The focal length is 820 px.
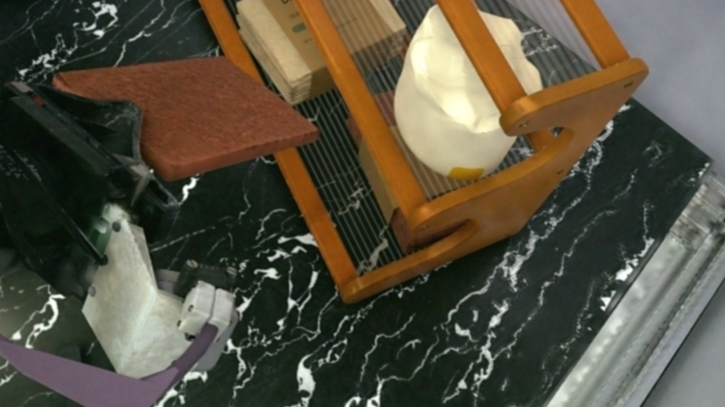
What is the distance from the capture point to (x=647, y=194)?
849mm

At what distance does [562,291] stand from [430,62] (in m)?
0.313

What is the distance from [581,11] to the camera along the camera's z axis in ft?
1.824

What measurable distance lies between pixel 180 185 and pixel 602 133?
439 millimetres

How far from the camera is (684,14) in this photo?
0.811m

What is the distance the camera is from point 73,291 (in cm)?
40.4

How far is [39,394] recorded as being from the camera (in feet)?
2.278

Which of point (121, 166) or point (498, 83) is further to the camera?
point (498, 83)

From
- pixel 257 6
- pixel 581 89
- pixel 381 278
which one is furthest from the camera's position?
pixel 257 6

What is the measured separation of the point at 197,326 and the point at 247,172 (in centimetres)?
45.9

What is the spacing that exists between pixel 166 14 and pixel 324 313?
0.352 meters

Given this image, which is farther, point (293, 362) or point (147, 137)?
point (293, 362)

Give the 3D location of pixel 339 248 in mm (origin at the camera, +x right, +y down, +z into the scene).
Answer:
(-20, 41, 756)

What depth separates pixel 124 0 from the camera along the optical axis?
0.859m

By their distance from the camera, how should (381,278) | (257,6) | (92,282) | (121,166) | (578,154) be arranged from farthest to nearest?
(257,6)
(381,278)
(578,154)
(92,282)
(121,166)

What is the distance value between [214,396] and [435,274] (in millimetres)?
231

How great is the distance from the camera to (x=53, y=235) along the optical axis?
0.378 m

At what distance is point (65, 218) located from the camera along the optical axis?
358 millimetres

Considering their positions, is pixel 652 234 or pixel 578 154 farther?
pixel 652 234

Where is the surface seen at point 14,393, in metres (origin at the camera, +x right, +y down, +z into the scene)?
(-0.288, 0.158, 0.692)

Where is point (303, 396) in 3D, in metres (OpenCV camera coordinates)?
(-0.051, 0.169, 0.721)

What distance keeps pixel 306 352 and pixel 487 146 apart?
26.8cm

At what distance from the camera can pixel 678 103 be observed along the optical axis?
89.9 cm
